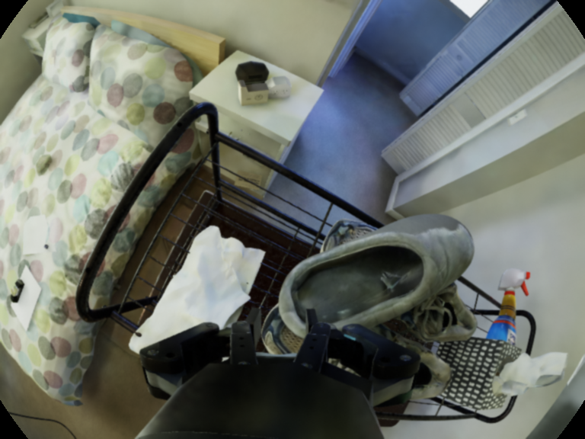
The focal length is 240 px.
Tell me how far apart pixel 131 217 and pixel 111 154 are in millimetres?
340

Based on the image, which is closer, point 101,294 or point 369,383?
point 369,383

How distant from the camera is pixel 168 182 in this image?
3.587ft

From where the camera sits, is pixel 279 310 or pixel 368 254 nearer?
pixel 279 310

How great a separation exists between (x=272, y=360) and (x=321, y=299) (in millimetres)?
138

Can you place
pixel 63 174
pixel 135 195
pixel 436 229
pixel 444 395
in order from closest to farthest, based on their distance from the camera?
pixel 135 195 → pixel 436 229 → pixel 444 395 → pixel 63 174

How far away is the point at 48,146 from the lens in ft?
2.570

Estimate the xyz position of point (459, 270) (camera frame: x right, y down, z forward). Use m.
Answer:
(0.187, 0.058, 0.215)

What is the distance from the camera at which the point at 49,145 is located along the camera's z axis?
786mm

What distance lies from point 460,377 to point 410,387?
0.315 meters

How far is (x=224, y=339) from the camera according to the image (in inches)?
5.10

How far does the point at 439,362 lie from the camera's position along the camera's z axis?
22.8 cm

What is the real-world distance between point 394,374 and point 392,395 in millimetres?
11

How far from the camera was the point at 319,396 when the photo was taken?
4.7 cm

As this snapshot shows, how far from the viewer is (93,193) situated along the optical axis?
0.817 m

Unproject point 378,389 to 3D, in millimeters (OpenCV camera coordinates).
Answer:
(37, 73, 78)

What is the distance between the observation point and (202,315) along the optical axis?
0.234 m
